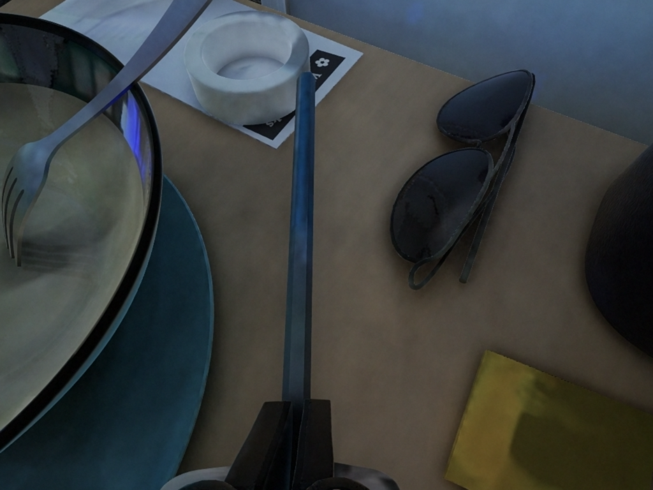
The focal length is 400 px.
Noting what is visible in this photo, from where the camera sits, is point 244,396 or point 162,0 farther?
point 162,0

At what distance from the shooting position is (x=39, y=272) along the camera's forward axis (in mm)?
181

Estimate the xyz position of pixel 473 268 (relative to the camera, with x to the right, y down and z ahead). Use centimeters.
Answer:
(7.2, 1.1, 19.6)

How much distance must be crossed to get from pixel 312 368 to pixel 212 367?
4.4 centimetres

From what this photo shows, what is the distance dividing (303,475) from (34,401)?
7.7cm

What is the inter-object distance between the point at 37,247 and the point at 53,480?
100 millimetres

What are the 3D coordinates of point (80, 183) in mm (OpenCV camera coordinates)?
(-120, -30, 195)

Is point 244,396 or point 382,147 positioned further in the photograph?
point 382,147

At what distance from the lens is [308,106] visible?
0.504ft

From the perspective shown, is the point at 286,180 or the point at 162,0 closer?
the point at 286,180

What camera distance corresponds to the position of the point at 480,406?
0.533 feet

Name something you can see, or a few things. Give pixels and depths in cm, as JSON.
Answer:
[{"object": "sunglasses", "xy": [426, 194], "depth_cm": 19.6}, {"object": "fork", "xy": [173, 24], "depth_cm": 14.1}, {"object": "white tape roll", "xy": [239, 101], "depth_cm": 22.2}, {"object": "blue stick", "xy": [306, 116], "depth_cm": 15.1}]

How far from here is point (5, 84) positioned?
0.610 feet

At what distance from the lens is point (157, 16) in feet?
0.944

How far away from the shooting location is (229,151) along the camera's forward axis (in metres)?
0.232

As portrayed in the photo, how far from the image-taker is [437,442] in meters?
0.161

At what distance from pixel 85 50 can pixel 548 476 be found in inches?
9.75

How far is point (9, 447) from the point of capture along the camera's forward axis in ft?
0.514
